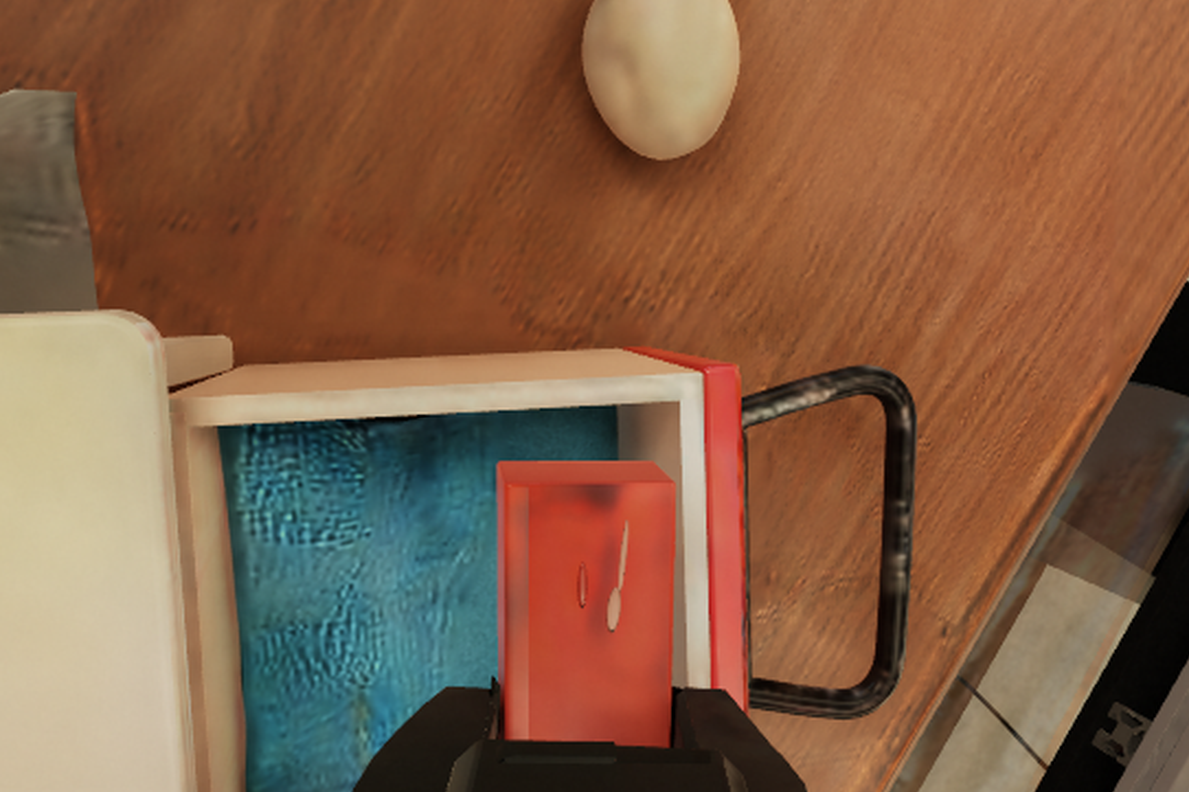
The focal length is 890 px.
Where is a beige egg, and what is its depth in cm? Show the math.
Location: (648, 34)
Endpoints: (581, 57), (739, 57)
Span in pixels = 739 - 581 = 158 px
Real span: about 4.3 cm
Depth = focal length * real span / span in pixels = 890 * 4.3 / 158 = 24.2 cm
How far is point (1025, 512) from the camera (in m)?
0.30
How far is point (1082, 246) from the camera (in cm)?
29.5
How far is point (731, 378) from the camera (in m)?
0.19
